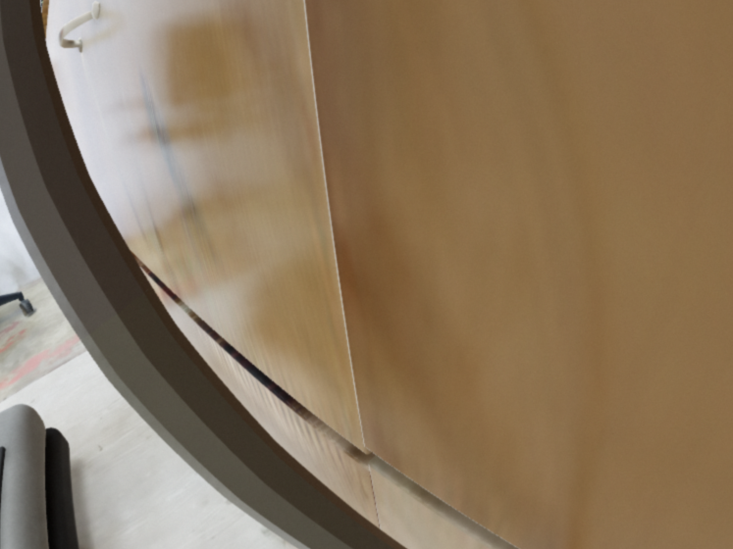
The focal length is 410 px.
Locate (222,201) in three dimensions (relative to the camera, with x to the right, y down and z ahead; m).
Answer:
(-0.046, -0.024, 0.124)

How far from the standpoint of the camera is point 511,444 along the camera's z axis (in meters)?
0.07

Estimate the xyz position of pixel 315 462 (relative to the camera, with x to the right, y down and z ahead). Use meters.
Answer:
(-0.023, 0.083, 0.166)

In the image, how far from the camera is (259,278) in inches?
4.91

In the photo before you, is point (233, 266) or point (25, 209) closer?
point (25, 209)

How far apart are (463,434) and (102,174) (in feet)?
1.22

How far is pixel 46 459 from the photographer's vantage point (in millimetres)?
485

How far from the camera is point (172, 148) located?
14.3 cm

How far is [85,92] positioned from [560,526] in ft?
1.33

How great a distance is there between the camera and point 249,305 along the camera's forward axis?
14.0 cm

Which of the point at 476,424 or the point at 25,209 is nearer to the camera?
the point at 25,209

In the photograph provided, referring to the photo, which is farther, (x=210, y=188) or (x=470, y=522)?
(x=210, y=188)

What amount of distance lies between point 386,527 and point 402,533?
1.2 cm

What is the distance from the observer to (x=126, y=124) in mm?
189

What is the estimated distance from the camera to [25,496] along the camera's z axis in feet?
1.15

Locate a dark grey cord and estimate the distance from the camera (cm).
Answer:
[13, 101], 1.9 cm

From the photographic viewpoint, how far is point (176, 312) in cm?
25.7

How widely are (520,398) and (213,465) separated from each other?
0.176 ft
